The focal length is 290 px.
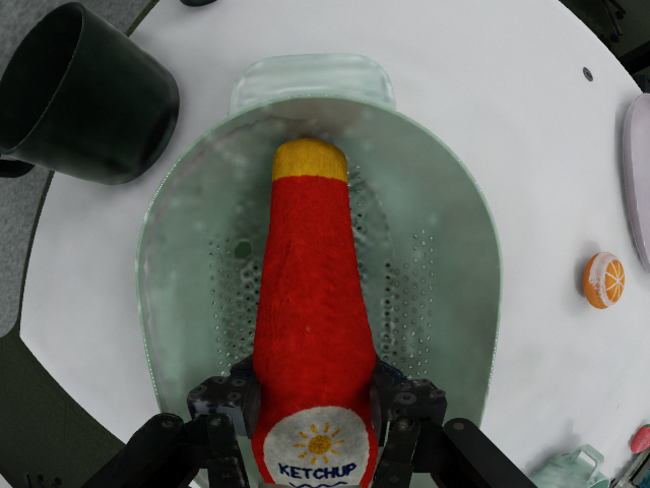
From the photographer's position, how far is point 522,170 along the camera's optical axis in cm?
21.2

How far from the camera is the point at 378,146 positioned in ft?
0.515

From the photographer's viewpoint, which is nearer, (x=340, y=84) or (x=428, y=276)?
(x=340, y=84)

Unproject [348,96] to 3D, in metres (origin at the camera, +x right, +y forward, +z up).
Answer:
(0.010, 0.117, 0.065)

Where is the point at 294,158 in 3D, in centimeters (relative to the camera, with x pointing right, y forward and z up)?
(-1.5, 13.9, 4.2)

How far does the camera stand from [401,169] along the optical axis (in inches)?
6.53

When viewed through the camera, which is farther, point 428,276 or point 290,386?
point 428,276

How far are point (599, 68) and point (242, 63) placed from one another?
42.4 centimetres

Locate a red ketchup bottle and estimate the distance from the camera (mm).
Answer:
[307, 419], 121 mm

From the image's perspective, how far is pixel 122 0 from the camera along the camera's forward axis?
170 millimetres

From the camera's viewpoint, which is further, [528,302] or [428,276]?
[528,302]

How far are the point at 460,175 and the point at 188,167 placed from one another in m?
0.129

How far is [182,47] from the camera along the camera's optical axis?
209 mm

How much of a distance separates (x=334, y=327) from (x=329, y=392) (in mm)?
32

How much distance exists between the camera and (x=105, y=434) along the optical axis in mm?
851

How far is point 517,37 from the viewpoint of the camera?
8.04 inches

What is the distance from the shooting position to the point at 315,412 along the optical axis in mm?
121

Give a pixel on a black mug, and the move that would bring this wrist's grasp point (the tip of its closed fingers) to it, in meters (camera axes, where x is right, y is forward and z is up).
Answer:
[62,87], offset (-0.130, -0.084, 0.148)

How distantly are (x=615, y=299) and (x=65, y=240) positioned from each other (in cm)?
55.5
